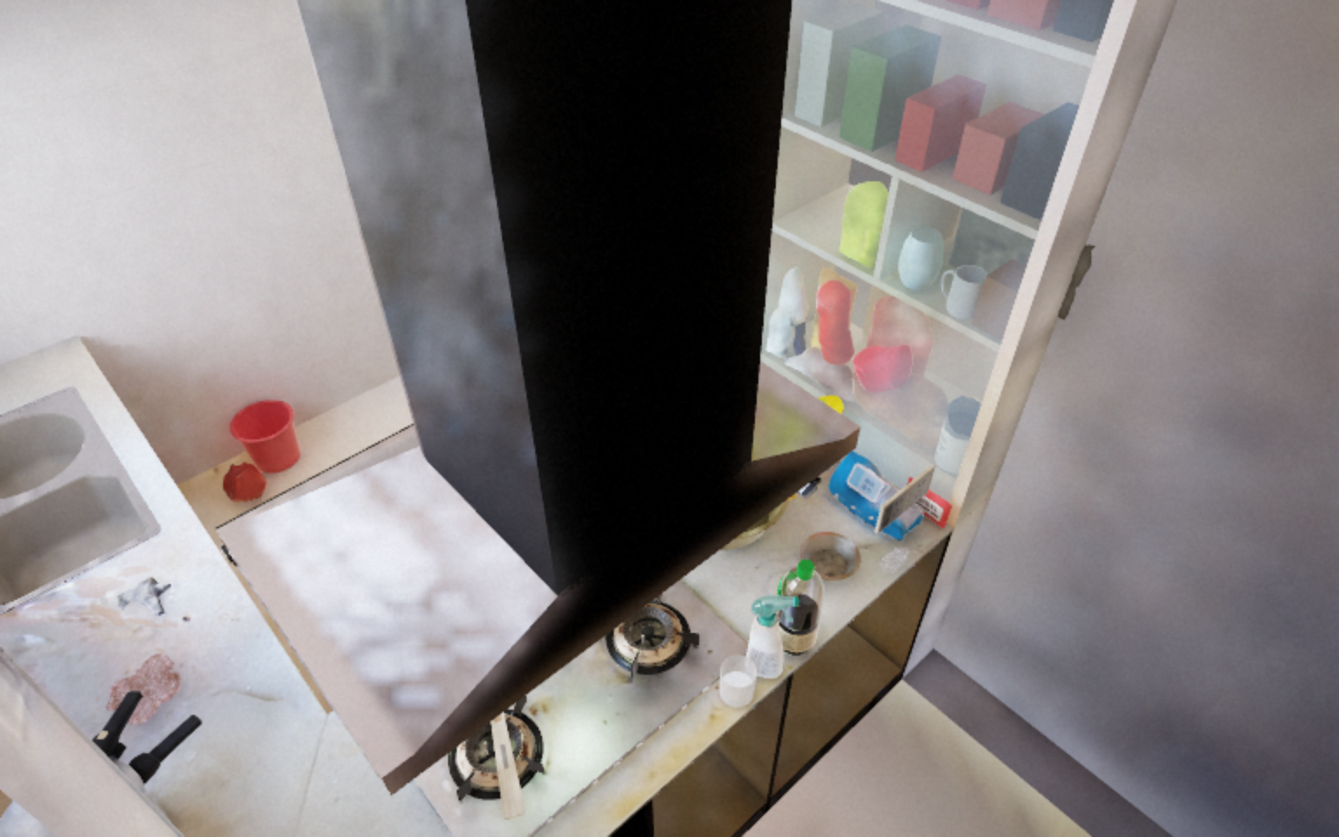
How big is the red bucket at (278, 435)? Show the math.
Real size ≈ 27.7 cm
Opposite edges: (258, 401), (270, 472)
Size in the image = √((270 − 258)² + (472 − 401)²) = 72 px
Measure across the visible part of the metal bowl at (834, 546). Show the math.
Real size ≈ 13.7 cm
Opposite edges: (810, 535), (852, 573)
Size in the image = √((852 − 810)² + (573 − 535)²) = 57 px
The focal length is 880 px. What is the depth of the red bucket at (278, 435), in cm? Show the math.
Depth = focal length × real size ÷ size in the image = 880 × 27.7 ÷ 72 = 338.6 cm
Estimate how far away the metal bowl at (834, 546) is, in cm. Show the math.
Depth = focal length × real size ÷ size in the image = 880 × 13.7 ÷ 57 = 211.5 cm
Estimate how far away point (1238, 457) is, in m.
1.744
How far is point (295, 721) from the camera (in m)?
1.850
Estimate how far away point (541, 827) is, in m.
1.685
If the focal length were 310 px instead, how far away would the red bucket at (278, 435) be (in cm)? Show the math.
Depth = focal length × real size ÷ size in the image = 310 × 27.7 ÷ 72 = 119.3 cm
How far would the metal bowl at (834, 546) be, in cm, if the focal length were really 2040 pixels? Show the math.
Depth = focal length × real size ÷ size in the image = 2040 × 13.7 ÷ 57 = 490.3 cm
